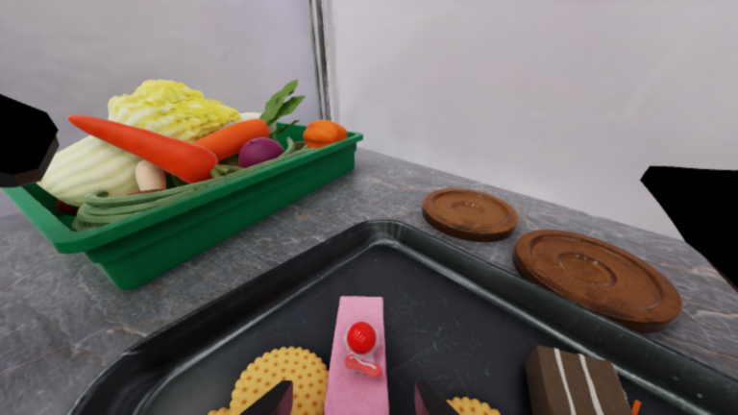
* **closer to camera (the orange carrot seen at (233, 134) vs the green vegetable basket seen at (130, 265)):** the green vegetable basket
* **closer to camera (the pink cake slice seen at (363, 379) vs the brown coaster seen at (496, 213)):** the pink cake slice
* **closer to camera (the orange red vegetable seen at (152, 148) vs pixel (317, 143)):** the orange red vegetable seen at (152, 148)
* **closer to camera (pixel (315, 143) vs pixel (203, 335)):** pixel (203, 335)
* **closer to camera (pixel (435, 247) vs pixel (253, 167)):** pixel (435, 247)
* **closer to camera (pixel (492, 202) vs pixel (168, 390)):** pixel (168, 390)
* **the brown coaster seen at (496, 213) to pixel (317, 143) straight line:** 279mm
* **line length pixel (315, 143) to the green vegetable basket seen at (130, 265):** 273mm
